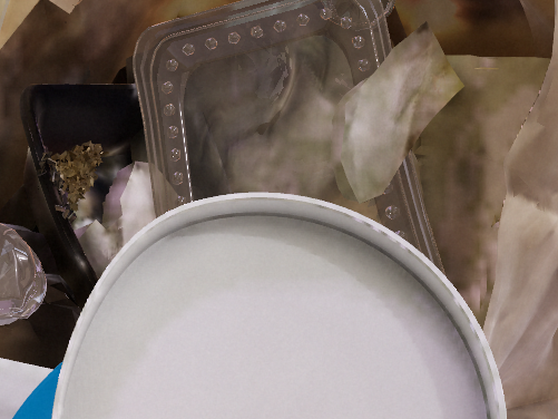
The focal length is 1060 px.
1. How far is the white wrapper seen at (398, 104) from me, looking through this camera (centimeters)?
52.9 cm
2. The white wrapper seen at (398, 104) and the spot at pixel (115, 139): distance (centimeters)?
16.0 cm
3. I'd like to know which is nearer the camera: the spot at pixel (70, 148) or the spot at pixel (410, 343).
the spot at pixel (410, 343)
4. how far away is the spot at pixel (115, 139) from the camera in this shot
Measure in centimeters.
58.5 cm
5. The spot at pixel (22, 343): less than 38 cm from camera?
no
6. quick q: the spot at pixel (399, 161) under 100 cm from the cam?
yes
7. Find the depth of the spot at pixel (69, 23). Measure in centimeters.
52.3 cm
